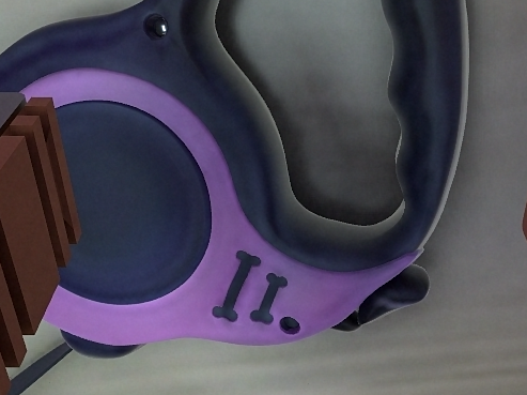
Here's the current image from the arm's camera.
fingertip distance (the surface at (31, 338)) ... 16.3 cm
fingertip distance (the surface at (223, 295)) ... 9.5 cm
